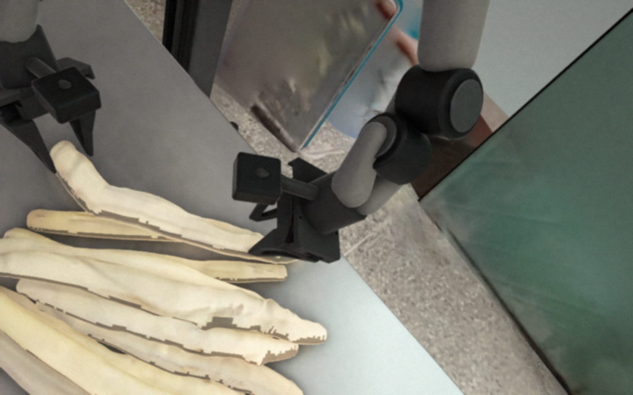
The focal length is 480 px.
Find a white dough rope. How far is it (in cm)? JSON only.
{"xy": [141, 283], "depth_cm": 48.9}
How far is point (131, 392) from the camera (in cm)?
45.6
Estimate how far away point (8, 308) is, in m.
0.457
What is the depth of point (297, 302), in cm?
60.0
